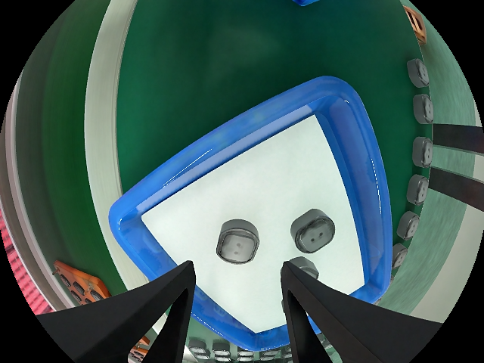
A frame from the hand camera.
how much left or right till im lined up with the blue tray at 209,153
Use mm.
13mm left
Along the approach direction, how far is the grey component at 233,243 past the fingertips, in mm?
18mm
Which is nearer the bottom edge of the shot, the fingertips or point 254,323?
Point 254,323
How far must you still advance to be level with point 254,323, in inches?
1.3in
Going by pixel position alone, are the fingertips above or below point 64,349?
Above
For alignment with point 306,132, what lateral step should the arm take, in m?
0.040m right
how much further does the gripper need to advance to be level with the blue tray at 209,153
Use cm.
1.2cm
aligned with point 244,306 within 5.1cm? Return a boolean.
False
